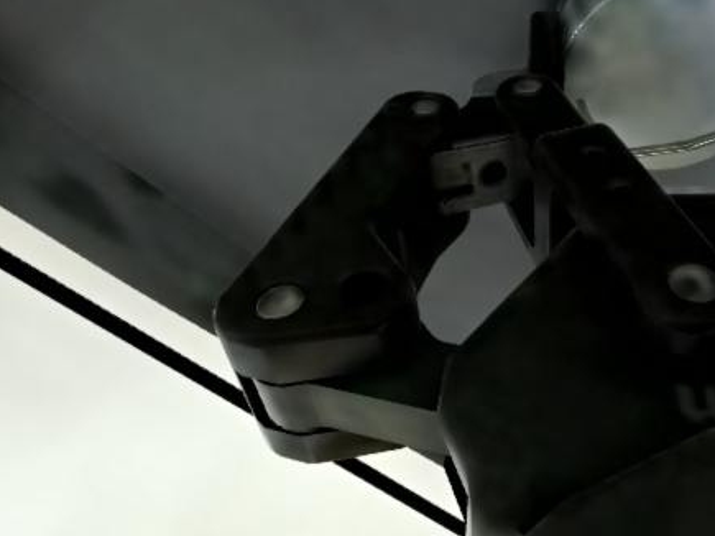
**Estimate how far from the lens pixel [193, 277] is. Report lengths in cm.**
21.9 cm.

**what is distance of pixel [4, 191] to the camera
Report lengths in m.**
0.199 m.

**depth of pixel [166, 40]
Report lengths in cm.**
18.1 cm.

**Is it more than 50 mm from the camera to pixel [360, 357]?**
Yes.

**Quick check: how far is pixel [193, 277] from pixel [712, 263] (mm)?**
175 mm.

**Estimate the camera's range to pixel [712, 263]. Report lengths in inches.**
2.7 in.

